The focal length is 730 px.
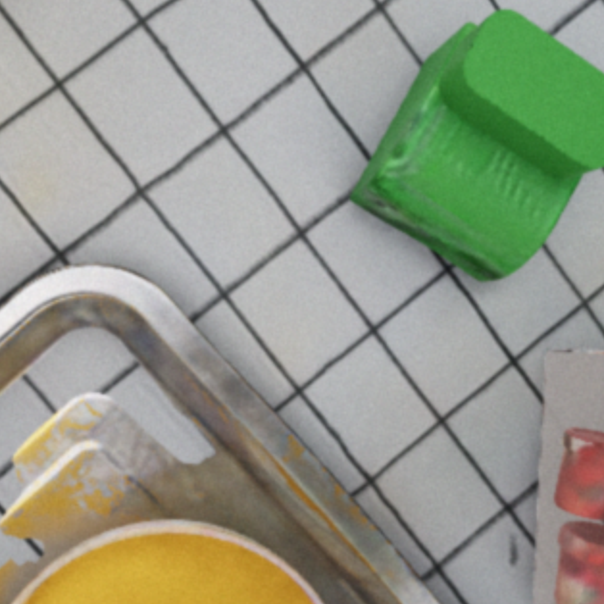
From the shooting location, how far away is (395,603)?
274 millimetres

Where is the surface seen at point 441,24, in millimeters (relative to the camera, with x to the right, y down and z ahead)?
(52, -104, 300)

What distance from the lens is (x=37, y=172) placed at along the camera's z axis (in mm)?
261

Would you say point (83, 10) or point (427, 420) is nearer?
point (83, 10)

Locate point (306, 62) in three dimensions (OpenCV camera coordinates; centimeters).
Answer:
(0.1, -8.8, 28.7)

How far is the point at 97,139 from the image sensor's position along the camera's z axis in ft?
0.88

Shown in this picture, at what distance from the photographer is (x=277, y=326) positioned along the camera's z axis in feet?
0.92

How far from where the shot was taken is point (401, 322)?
0.29 m

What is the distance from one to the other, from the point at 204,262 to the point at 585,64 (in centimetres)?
14.0

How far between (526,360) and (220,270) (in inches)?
5.13

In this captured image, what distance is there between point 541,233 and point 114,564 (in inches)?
7.25

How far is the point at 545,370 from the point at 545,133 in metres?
0.10

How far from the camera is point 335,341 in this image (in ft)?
0.94

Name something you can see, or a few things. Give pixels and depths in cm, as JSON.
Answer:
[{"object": "green toy block", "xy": [539, 127], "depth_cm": 24.7}]

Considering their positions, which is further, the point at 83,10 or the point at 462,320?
the point at 462,320

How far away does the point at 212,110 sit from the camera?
0.912ft

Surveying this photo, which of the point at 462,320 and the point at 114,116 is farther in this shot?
the point at 462,320

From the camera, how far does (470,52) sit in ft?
0.80
